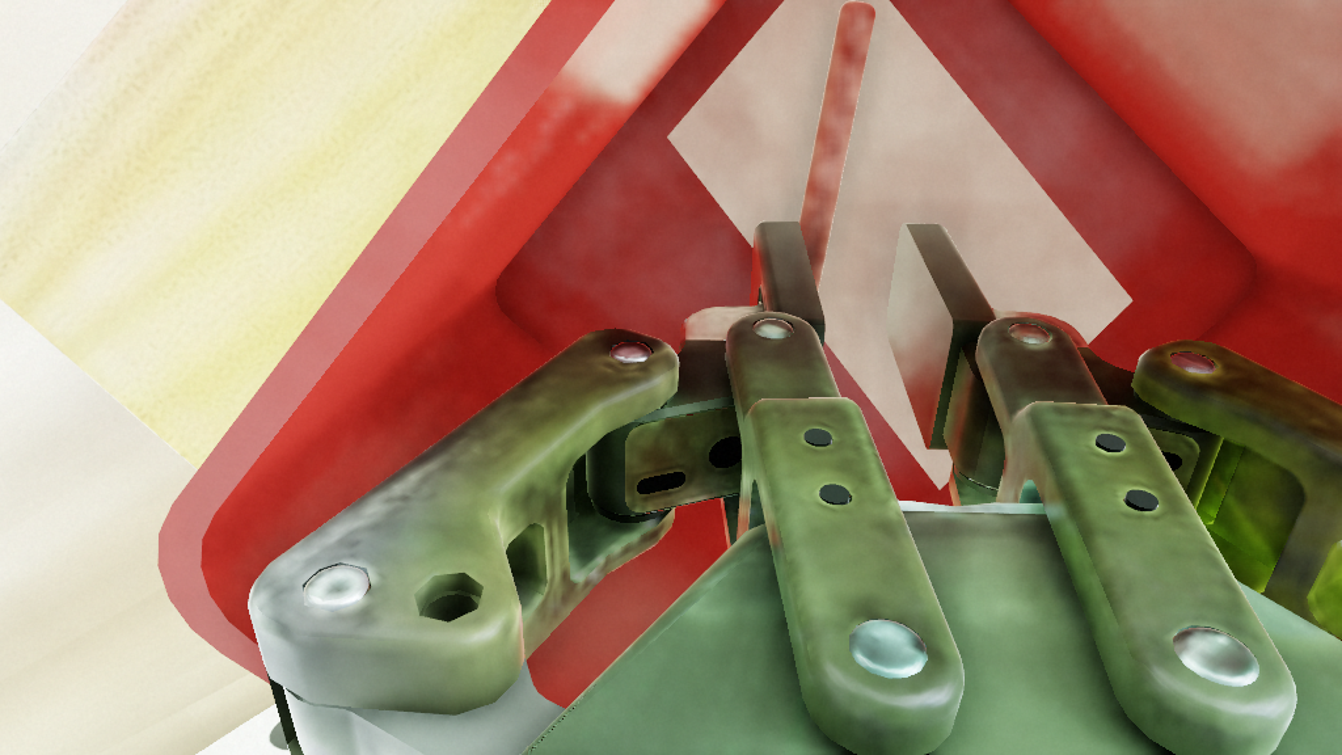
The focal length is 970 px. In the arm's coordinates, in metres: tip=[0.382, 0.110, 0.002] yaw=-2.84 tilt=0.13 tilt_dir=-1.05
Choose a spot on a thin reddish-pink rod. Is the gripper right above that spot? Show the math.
Thin reddish-pink rod: pixel (821, 164)
Spot straight below the gripper: (834, 252)
Gap right in the picture ≈ -0.004 m
Gap up in the picture ≈ 0.018 m
Picture right, in the arm's axes = (cos(yaw), sin(yaw)) = (cos(-2.84), sin(-2.84)) = (-0.955, -0.297)
Picture up, in the arm's axes = (-sin(yaw), cos(yaw)) = (0.297, -0.955)
Move = gap right × picture right + gap up × picture up = -0.004 × (-0.955, -0.297) + 0.018 × (0.297, -0.955) = (0.009, -0.016) m
New position = tip + move = (0.382, 0.110) + (0.009, -0.016) = (0.391, 0.094) m
Distance to move = √(0.009² + (-0.016)²) = 0.018 m
Lined up (within 0.02 m)? 0.018 < 0.02, so yes
